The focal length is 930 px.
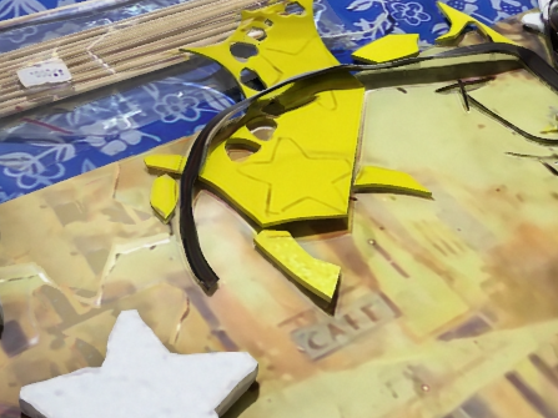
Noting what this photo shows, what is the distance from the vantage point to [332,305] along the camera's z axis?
13.81 inches

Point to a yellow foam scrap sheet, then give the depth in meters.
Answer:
(325,156), 0.401 meters

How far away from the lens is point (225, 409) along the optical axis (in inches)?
12.18

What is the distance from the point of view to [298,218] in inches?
14.62

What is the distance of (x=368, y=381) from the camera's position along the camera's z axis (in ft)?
1.078

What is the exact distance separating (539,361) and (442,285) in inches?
1.81

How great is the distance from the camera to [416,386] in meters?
0.329

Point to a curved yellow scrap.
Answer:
(366, 180)

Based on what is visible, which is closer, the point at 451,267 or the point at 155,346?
the point at 155,346

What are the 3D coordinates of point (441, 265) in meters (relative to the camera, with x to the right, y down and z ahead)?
(0.064, 0.022, 0.370)

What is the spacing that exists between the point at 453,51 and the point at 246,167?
0.435 ft

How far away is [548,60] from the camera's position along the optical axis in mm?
476

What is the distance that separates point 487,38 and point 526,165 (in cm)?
8.9

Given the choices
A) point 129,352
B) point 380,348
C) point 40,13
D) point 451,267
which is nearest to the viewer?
point 129,352

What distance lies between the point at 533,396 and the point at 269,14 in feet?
0.758

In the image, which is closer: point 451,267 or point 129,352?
point 129,352

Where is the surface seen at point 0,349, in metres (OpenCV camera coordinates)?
(-0.097, 0.049, 0.322)

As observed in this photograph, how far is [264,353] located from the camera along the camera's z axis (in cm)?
33.2

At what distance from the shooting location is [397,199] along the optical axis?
394 millimetres
